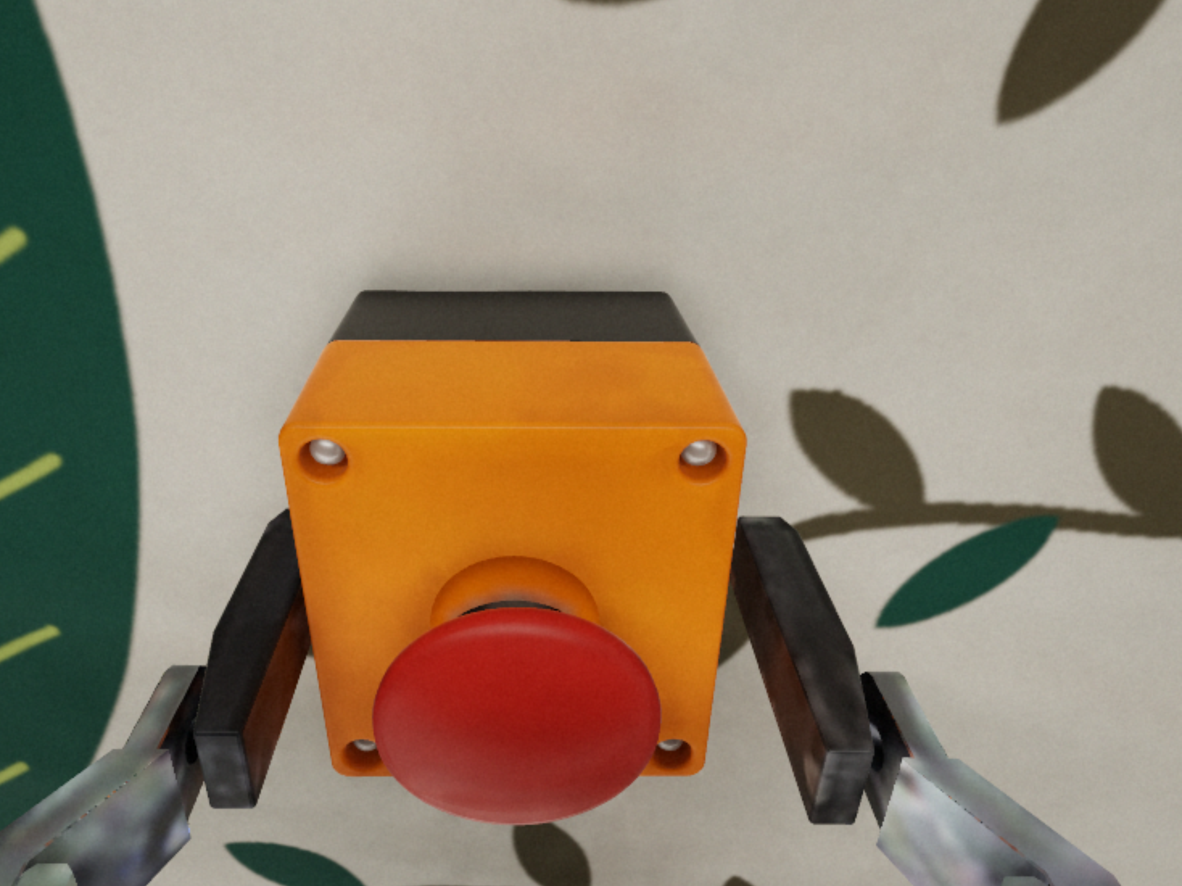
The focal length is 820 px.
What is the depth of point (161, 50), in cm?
15.7
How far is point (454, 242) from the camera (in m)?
0.173
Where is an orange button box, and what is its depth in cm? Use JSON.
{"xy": [442, 572], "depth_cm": 13.5}
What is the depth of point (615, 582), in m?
0.136
